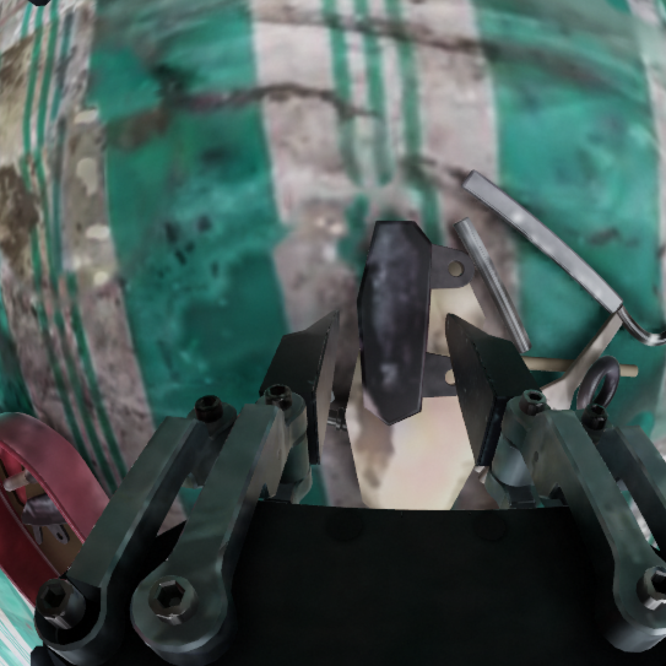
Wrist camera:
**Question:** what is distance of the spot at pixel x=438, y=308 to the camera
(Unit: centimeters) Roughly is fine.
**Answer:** 15 cm.

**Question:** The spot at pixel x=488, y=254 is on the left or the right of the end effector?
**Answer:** Right.

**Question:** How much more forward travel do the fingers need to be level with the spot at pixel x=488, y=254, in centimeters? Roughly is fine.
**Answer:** 2 cm.

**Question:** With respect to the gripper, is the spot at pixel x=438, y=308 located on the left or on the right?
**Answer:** Right.

